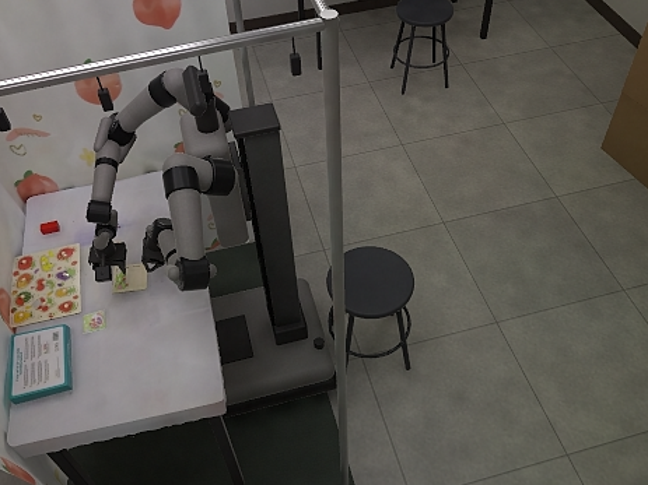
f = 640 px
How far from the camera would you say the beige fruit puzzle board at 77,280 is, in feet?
Around 6.6 ft.
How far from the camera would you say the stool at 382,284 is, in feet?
Around 7.6 ft.
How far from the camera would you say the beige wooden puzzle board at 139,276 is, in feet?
Around 6.7 ft.
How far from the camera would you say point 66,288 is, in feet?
Around 6.6 ft.
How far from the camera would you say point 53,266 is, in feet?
Around 6.8 ft.
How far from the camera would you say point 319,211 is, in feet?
Around 10.5 ft.
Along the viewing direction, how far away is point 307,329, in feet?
Its depth is about 8.0 ft.
